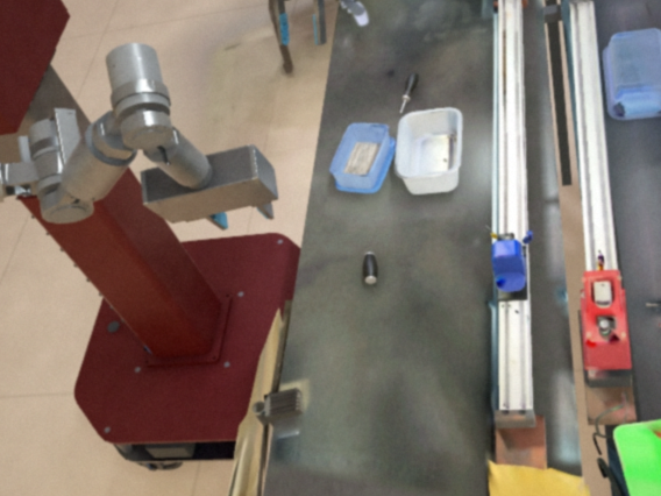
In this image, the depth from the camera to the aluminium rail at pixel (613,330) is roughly 3 ft.
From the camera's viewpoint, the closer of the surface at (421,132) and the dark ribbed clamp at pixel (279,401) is the dark ribbed clamp at pixel (279,401).
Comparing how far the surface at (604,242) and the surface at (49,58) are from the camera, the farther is the surface at (49,58).
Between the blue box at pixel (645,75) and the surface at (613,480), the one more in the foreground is the surface at (613,480).
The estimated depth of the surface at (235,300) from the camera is 6 ft.
